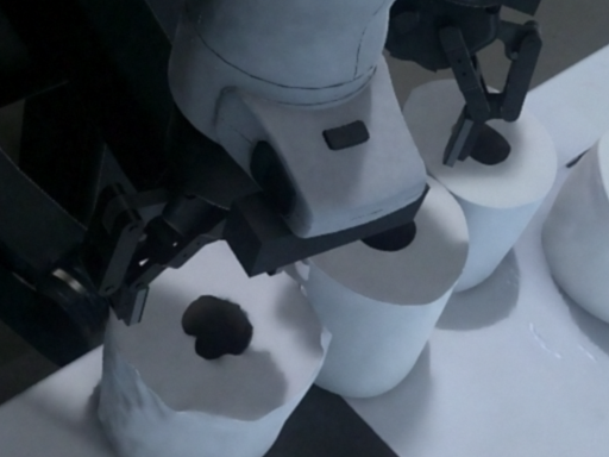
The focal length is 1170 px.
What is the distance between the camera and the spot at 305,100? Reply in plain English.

The spot at 305,100 appears at a camera distance of 48.7 centimeters.

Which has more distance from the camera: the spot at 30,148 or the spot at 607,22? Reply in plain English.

For the spot at 607,22 versus the spot at 30,148, the deeper object is the spot at 607,22.

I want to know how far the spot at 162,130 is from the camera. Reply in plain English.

The distance from the camera to the spot at 162,130 is 120.1 centimeters.

